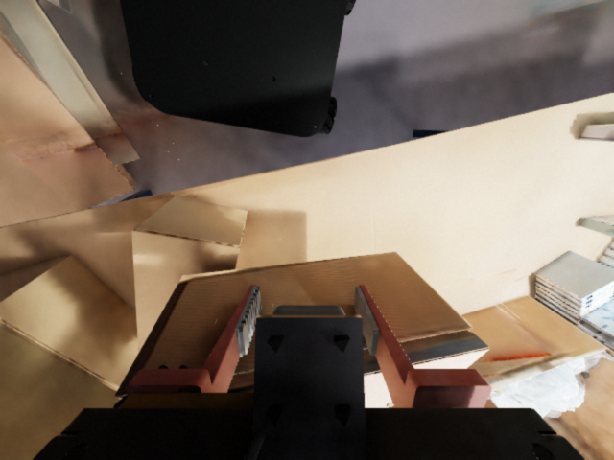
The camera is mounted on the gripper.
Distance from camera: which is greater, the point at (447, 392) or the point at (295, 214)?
The point at (295, 214)
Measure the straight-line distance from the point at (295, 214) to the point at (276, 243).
58 millimetres
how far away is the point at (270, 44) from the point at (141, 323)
713 millimetres
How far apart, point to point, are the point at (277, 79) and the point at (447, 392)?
742 millimetres
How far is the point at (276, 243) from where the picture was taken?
311 millimetres
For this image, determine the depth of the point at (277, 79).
586 millimetres
